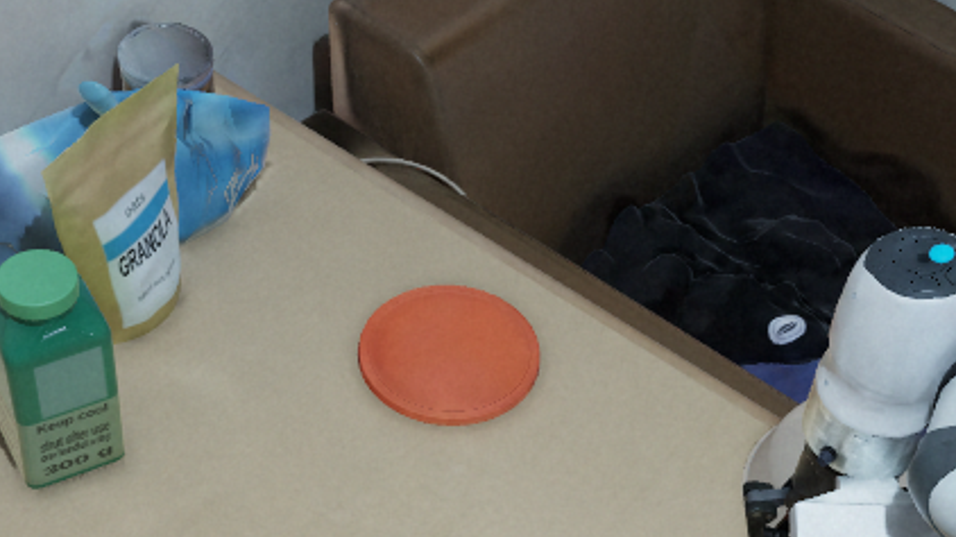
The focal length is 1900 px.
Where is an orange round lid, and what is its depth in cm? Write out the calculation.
Pixel: (445, 384)
Opposite edges: (358, 355), (539, 355)
Span in the image = 539 - 358 = 181 px
Real span: about 15.6 cm
Distance = focal length * real span / span in the image = 1900 * 15.6 / 181 = 163.8 cm
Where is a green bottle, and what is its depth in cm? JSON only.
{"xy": [64, 411], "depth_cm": 145.0}
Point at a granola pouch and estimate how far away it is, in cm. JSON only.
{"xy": [100, 214], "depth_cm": 151.1}
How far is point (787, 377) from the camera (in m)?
1.94
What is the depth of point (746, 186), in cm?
226.1
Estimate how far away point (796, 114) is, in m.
2.44
